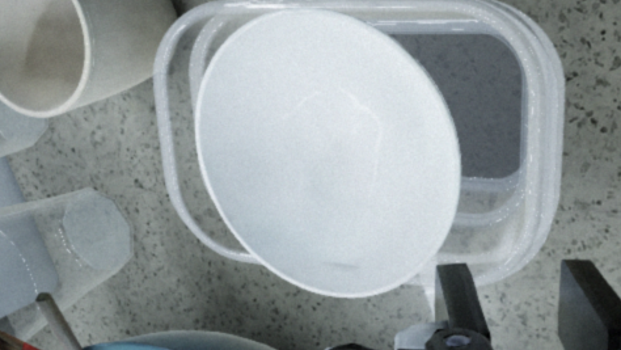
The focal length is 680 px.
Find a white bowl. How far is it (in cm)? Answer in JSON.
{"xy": [377, 168], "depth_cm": 34.7}
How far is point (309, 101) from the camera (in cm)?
34.7
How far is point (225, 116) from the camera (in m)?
0.327
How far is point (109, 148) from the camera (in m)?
0.499
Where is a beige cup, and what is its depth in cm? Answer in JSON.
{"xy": [42, 32], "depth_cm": 42.9}
